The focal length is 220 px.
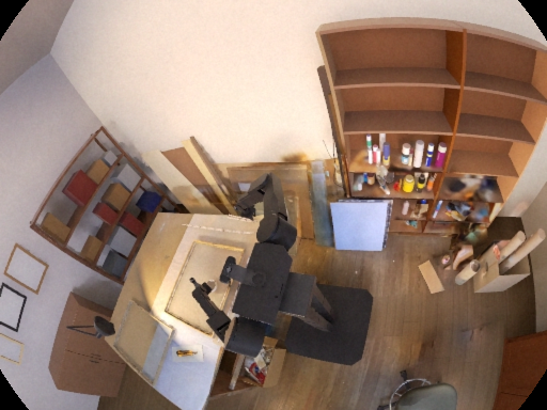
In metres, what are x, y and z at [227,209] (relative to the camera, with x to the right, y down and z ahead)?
(-0.554, 0.057, 2.584)

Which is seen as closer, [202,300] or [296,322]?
[202,300]

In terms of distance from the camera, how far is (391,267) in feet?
5.710

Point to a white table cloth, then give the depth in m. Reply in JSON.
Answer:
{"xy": [171, 380], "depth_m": 0.964}

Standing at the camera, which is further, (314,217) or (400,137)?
(314,217)

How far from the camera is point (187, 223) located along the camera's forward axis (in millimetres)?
1745

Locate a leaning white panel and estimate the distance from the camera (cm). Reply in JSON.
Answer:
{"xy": [354, 233], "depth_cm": 184.4}

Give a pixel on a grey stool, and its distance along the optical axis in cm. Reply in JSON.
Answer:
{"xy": [413, 397], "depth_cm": 70.9}

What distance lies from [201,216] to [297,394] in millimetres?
1728

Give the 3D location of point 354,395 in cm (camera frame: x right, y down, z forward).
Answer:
(63.9, 151.2, 119.5)

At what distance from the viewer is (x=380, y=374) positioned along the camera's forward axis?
1.231 metres

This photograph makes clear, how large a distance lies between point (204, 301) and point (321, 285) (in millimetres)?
992

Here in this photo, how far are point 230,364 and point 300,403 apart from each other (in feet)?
2.478

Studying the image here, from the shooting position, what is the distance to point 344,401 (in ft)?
3.890

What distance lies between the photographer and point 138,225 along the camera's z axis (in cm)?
242.6

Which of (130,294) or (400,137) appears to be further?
(130,294)

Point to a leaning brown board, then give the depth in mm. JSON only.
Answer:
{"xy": [232, 169], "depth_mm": 2158}

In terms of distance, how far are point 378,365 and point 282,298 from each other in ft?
4.482

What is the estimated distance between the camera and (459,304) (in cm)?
126.7

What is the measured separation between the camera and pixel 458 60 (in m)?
0.615

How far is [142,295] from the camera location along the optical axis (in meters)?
1.450
